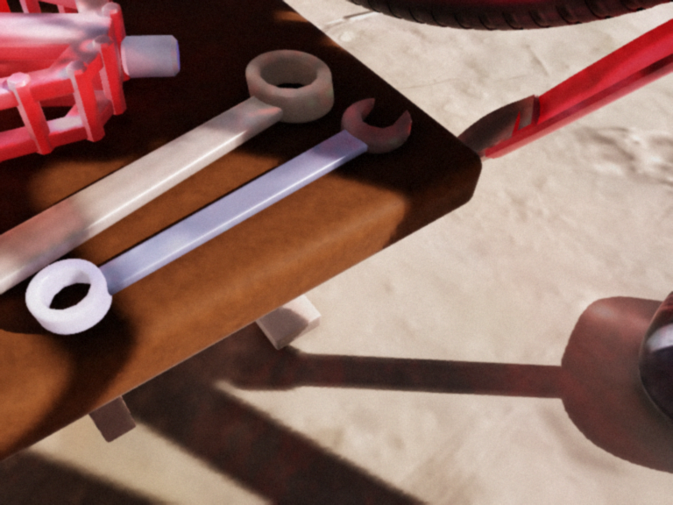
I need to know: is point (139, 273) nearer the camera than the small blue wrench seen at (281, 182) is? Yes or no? Yes.
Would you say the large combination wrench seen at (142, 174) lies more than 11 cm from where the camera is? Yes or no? Yes.
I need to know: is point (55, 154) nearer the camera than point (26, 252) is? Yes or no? No.
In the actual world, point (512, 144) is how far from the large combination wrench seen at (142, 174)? 25.1 cm.
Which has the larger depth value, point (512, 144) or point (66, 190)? Point (512, 144).
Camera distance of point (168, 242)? 14.7 cm.
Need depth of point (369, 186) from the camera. 17.1 cm.
